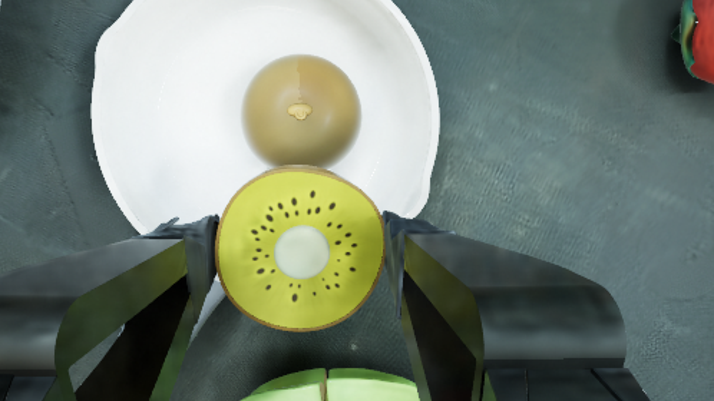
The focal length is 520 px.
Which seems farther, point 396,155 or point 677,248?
point 677,248

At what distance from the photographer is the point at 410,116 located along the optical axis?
0.654ft

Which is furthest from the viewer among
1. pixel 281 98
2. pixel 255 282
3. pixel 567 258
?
pixel 567 258

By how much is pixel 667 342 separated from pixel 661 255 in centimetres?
3.7

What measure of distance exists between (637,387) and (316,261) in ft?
0.28

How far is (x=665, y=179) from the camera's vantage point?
22.4 centimetres

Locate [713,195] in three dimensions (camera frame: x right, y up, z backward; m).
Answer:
(0.147, 0.002, -0.226)

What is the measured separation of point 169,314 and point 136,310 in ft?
0.08

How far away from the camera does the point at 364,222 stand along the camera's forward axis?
141 mm

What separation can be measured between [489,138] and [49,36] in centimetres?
18.1

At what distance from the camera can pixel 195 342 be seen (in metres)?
0.21

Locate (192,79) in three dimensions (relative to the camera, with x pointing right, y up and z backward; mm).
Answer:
(-65, 48, -200)

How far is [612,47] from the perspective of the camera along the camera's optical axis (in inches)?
8.56

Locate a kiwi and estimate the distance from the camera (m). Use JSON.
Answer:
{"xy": [306, 254], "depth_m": 0.139}

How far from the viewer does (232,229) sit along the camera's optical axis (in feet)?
0.44

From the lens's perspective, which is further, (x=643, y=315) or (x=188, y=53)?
(x=643, y=315)

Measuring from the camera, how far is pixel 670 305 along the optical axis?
22.8cm

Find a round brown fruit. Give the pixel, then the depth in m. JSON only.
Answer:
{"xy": [310, 95], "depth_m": 0.173}

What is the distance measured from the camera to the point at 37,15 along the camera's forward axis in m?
0.20
